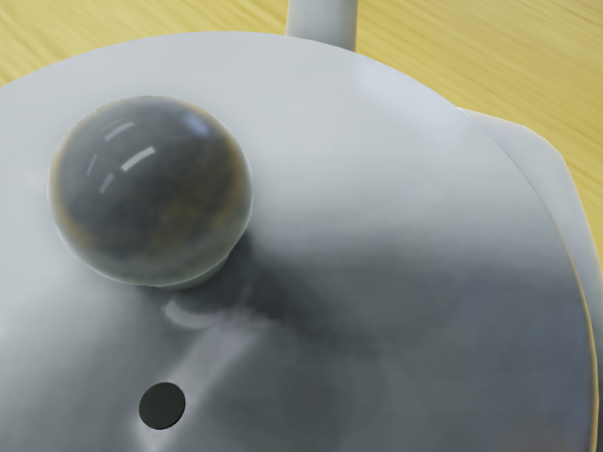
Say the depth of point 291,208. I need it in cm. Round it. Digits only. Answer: 3
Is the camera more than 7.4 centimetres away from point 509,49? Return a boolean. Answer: True
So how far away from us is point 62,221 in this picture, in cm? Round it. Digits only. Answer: 2
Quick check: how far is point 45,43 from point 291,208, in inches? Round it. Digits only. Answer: 7
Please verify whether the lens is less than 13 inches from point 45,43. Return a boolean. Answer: True
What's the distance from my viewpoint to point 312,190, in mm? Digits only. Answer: 32
